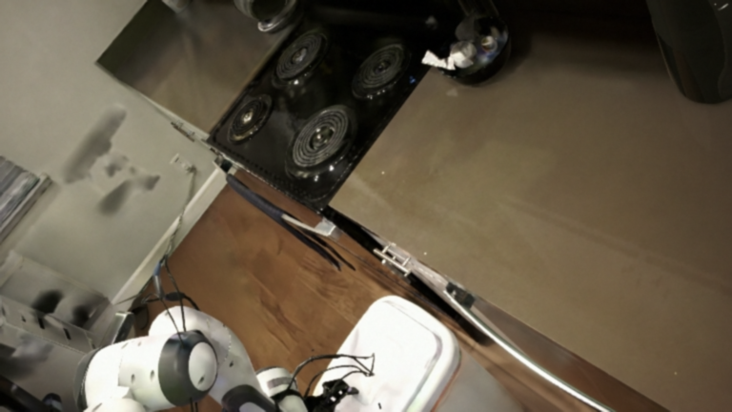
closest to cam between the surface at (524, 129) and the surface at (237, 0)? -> The surface at (524, 129).
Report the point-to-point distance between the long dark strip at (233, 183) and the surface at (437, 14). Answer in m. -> Around 0.79 meters.
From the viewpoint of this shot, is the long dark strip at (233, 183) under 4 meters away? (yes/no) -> Yes.
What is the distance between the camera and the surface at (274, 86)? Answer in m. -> Around 1.80 meters.
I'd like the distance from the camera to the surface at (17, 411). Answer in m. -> Around 2.13 meters.
